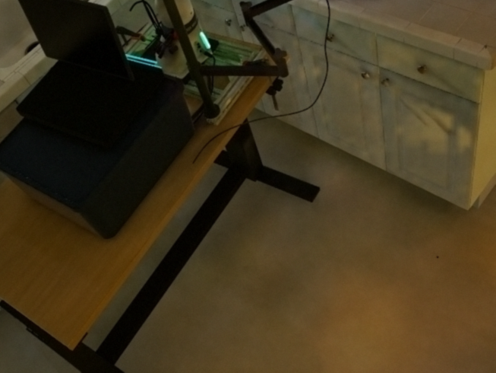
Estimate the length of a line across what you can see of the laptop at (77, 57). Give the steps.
Actual size ≈ 38.5 cm
Edges: (52, 127), (97, 3)
Apparent size = √((97 - 52)² + (127 - 3)²) = 132 px
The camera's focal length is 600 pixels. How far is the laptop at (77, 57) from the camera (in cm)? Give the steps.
Depth = focal length · actual size / apparent size = 600 · 38.5 / 132 = 175.0 cm
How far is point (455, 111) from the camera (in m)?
1.896
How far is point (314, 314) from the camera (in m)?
2.281
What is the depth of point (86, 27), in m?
1.670
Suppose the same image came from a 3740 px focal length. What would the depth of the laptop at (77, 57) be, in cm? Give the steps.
Depth = focal length · actual size / apparent size = 3740 · 38.5 / 132 = 1090.8 cm
